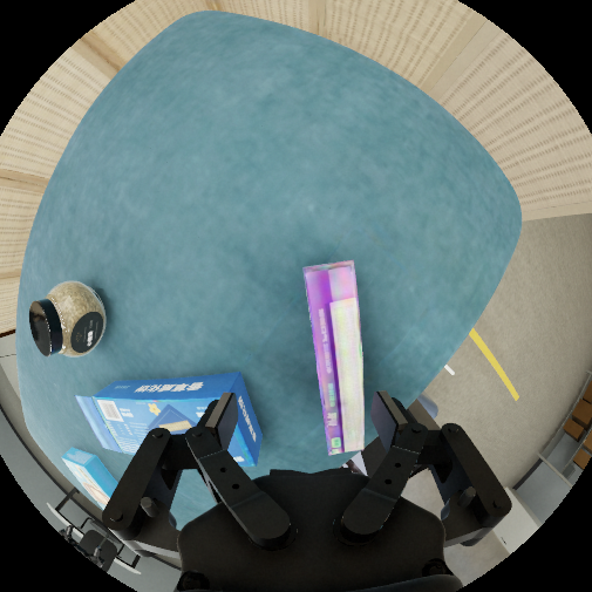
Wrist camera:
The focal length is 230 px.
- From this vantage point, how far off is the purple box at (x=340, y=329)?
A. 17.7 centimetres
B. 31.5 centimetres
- A
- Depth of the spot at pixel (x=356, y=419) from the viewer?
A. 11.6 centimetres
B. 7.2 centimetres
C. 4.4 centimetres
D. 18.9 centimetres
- D
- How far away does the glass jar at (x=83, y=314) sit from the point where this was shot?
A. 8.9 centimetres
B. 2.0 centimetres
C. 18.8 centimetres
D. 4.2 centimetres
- C
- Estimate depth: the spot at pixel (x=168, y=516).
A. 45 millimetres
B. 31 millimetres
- A
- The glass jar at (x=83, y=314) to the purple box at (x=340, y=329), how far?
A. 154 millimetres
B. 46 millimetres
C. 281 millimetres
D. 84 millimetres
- C
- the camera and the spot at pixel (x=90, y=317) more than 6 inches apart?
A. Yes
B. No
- A
